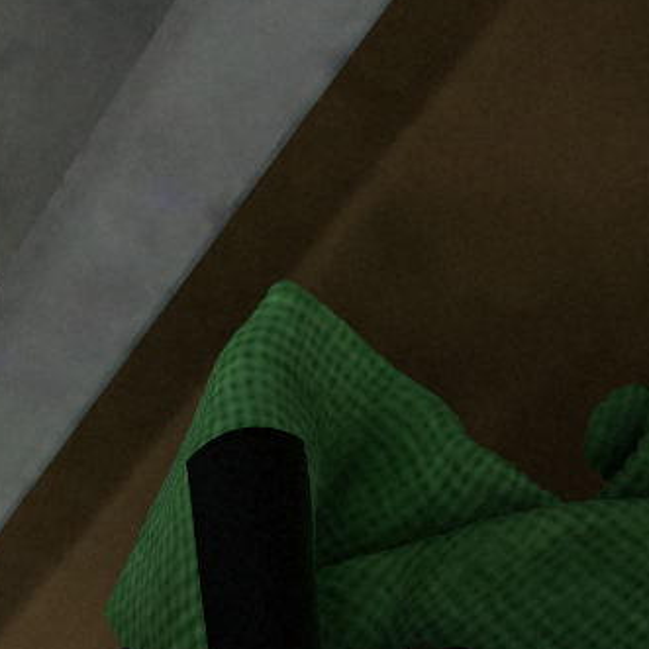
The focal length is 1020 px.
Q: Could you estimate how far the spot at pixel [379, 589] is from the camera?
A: Approximately 12 centimetres
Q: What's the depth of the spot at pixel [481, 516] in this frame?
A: Approximately 12 centimetres
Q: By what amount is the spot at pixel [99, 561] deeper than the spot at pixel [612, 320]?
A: Approximately 3 centimetres
